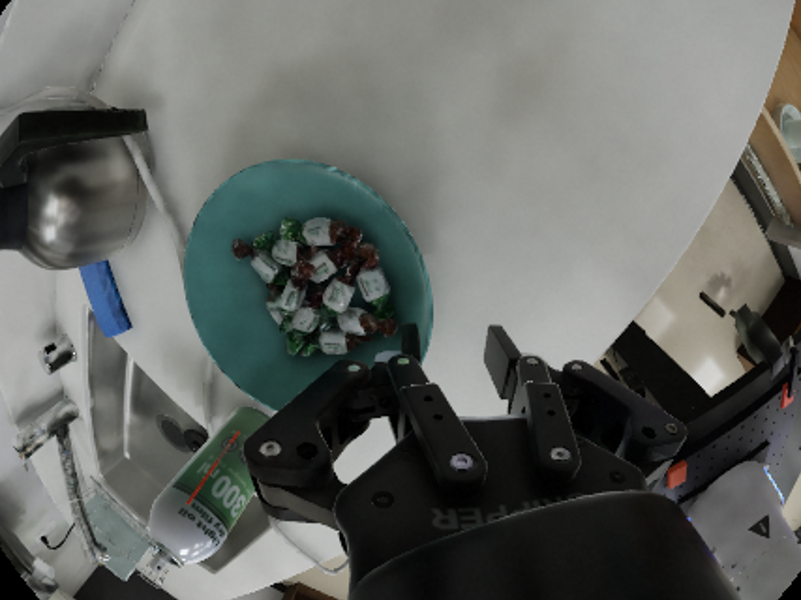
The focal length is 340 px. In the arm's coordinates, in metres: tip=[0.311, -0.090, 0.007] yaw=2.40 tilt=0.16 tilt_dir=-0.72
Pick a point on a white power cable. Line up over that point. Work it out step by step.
White power cable: at (166, 216)
Spot straight below the gripper: (452, 294)
Offset right in the image ≈ -0.253 m
Offset up in the image ≈ 0.053 m
Image right, in the arm's axes = (cos(yaw), sin(yaw)) = (cos(2.40), sin(2.40)) = (-0.737, 0.675)
Image up, in the arm's axes = (-sin(yaw), cos(yaw)) = (-0.675, -0.737)
Move = offset right × image right + offset up × image up = -0.253 × (-0.737, 0.675) + 0.053 × (-0.675, -0.737) = (0.151, -0.210) m
Target = tip + move = (0.311, -0.090) + (0.151, -0.210) = (0.462, -0.300) m
Length of the move = √(0.151² + (-0.210)²) = 0.259 m
Lined up to begin with (within 0.02 m)? 0.259 ≥ 0.02, so no
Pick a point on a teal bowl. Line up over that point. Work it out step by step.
Teal bowl: at (246, 325)
Spot straight below the gripper: (452, 294)
Offset right in the image ≈ -0.159 m
Offset up in the image ≈ -0.033 m
Image right, in the arm's axes = (cos(yaw), sin(yaw)) = (cos(2.40), sin(2.40)) = (-0.737, 0.675)
Image up, in the arm's axes = (-sin(yaw), cos(yaw)) = (-0.675, -0.737)
Move = offset right × image right + offset up × image up = -0.159 × (-0.737, 0.675) + (-0.033) × (-0.675, -0.737) = (0.139, -0.083) m
Target = tip + move = (0.311, -0.090) + (0.139, -0.083) = (0.450, -0.173) m
Length of the move = √(0.139² + (-0.083)²) = 0.162 m
Lined up to begin with (within 0.02 m)? 0.162 ≥ 0.02, so no
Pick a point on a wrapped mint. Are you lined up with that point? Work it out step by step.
Wrapped mint: at (304, 314)
Spot straight below the gripper: (452, 294)
Offset right in the image ≈ -0.108 m
Offset up in the image ≈ -0.020 m
Image right, in the arm's axes = (cos(yaw), sin(yaw)) = (cos(2.40), sin(2.40)) = (-0.737, 0.675)
Image up, in the arm's axes = (-sin(yaw), cos(yaw)) = (-0.675, -0.737)
Move = offset right × image right + offset up × image up = -0.108 × (-0.737, 0.675) + (-0.020) × (-0.675, -0.737) = (0.093, -0.058) m
Target = tip + move = (0.311, -0.090) + (0.093, -0.058) = (0.404, -0.148) m
Length of the move = √(0.093² + (-0.058)²) = 0.110 m
Lined up (within 0.02 m)? 0.110 ≥ 0.02, so no
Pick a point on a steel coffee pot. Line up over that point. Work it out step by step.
Steel coffee pot: at (94, 182)
Spot straight below the gripper: (452, 294)
Offset right in the image ≈ -0.286 m
Offset up in the image ≈ 0.090 m
Image right, in the arm's axes = (cos(yaw), sin(yaw)) = (cos(2.40), sin(2.40)) = (-0.737, 0.675)
Image up, in the arm's axes = (-sin(yaw), cos(yaw)) = (-0.675, -0.737)
Move = offset right × image right + offset up × image up = -0.286 × (-0.737, 0.675) + 0.090 × (-0.675, -0.737) = (0.150, -0.259) m
Target = tip + move = (0.311, -0.090) + (0.150, -0.259) = (0.461, -0.349) m
Length of the move = √(0.150² + (-0.259)²) = 0.299 m
Lined up to begin with (within 0.02 m)? 0.299 ≥ 0.02, so no
